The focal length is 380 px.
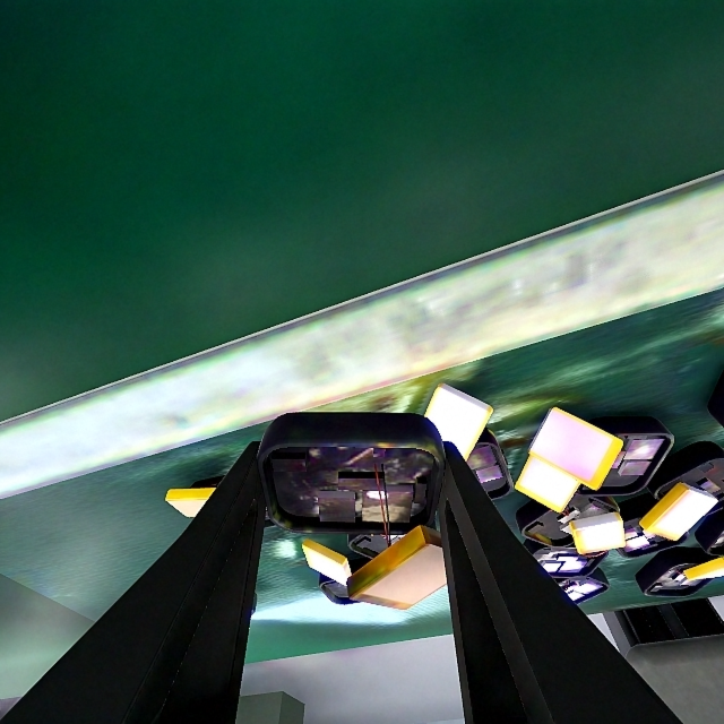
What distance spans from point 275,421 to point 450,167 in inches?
3.92

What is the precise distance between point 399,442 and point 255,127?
0.349ft

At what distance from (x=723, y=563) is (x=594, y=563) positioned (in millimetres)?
73

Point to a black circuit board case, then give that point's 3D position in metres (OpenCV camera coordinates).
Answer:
[332, 467], at (-0.008, 0.030, 0.107)

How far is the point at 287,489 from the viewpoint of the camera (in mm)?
113

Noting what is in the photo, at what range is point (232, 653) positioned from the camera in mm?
88

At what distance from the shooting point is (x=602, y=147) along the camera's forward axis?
12.4 centimetres

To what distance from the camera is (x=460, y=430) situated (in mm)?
176

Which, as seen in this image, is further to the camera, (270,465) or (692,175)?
(692,175)

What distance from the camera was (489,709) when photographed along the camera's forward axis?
84mm

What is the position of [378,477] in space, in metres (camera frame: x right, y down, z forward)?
(0.005, 0.032, 0.106)

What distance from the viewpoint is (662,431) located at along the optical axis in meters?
0.181

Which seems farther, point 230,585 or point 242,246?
point 242,246

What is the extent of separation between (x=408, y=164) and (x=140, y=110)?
8.5cm

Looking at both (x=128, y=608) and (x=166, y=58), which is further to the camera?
(x=166, y=58)

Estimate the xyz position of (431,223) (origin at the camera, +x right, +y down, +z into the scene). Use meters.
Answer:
(0.025, -0.050, 0.138)

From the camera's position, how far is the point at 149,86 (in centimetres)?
11.4

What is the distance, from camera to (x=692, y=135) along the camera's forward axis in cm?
12.2
